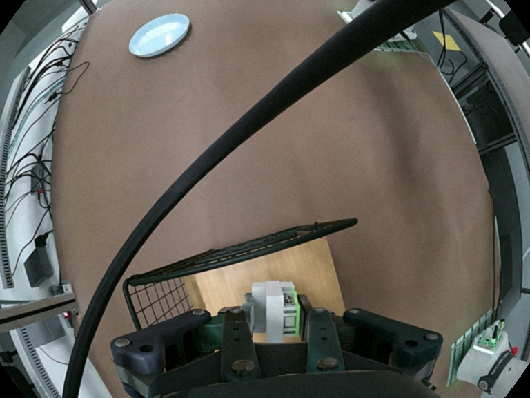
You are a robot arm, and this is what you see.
Operator: How far the fingers are from the black wire shelf at pixel column 208, row 278?
[A] 12cm
[B] 28cm
[C] 8cm
[D] 19cm
Robot: [C]
